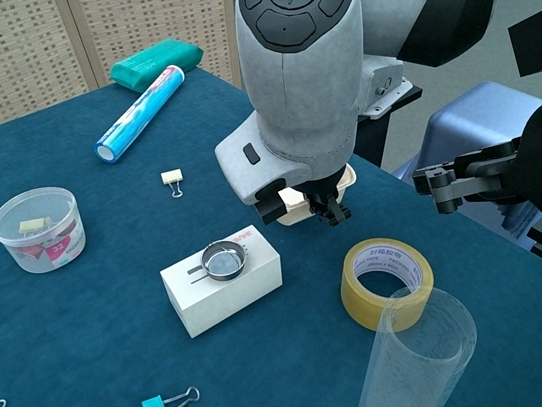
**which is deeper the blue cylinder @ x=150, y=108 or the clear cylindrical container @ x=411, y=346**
The blue cylinder.

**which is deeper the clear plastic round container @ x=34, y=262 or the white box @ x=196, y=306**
The clear plastic round container.

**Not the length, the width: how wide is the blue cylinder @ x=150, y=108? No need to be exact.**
4 centimeters.

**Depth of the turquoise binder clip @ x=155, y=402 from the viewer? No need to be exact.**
42 centimeters.

